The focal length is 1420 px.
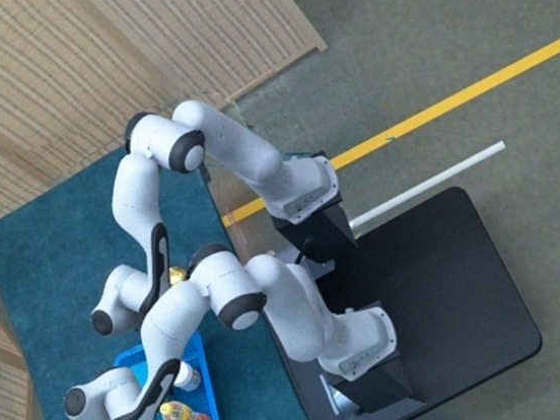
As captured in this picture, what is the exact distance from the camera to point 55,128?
4751 millimetres

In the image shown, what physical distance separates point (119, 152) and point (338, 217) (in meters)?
0.70

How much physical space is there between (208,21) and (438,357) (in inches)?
53.57

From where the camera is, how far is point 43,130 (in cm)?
472.5

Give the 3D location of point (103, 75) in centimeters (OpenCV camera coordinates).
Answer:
(-57.9, -44.2, 469.5)

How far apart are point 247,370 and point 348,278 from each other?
2.361 feet

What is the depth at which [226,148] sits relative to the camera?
142.71 inches

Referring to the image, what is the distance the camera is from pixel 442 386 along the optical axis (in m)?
4.27

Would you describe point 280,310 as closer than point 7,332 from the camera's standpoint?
Yes

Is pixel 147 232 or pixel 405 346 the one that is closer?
pixel 147 232

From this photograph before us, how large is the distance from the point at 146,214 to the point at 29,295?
0.95 m

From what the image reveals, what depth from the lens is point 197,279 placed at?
3241 mm

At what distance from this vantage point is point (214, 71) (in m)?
4.96

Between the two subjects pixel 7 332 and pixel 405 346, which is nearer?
pixel 405 346

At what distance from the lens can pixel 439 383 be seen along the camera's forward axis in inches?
168.26

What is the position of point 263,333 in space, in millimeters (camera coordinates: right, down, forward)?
(-46, 341, 3934)

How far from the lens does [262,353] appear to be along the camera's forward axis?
3.91 meters
